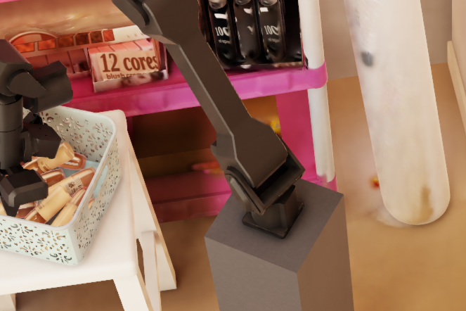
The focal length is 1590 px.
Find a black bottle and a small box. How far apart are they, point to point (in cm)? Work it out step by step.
Black bottle: pixel (269, 13), depth ≈ 247.4 cm
Small box: pixel (112, 58), depth ≈ 254.0 cm
Difference in the image plane ≈ 25.3 cm
Depth difference = 254.0 - 247.4 = 6.6 cm
Distance = √(difference in the image plane² + depth difference²) = √(25.3² + 6.6²) = 26.1 cm
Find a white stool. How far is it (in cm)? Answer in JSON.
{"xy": [0, 282], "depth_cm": 231.2}
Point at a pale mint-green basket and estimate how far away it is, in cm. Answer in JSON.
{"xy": [109, 153], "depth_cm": 230.5}
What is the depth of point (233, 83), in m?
2.563
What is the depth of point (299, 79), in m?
2.562
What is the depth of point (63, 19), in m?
2.524
